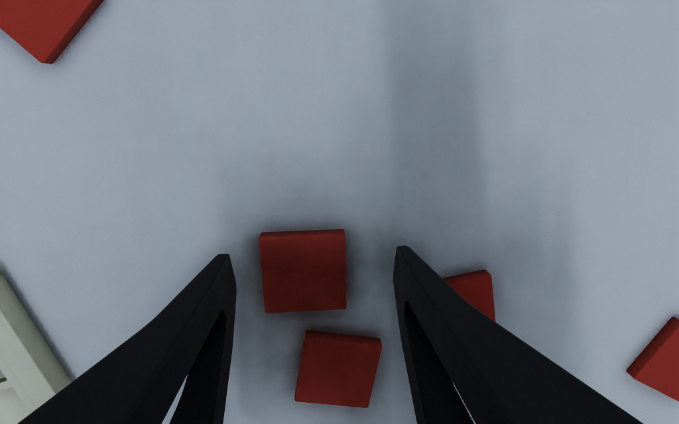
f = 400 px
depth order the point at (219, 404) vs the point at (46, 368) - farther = point at (46, 368)
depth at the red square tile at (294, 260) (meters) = 0.120
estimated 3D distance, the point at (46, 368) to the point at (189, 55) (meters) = 0.106
